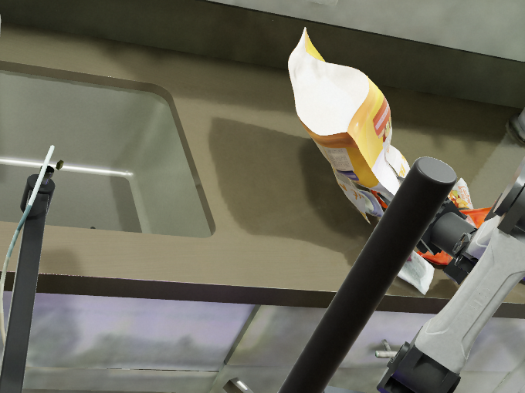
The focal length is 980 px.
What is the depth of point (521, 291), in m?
1.701
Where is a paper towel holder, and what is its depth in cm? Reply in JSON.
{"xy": [517, 134], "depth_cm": 212.1}
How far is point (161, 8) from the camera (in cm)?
183.5
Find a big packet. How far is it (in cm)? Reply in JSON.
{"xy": [355, 129], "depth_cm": 143.3}
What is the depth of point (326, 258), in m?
1.574
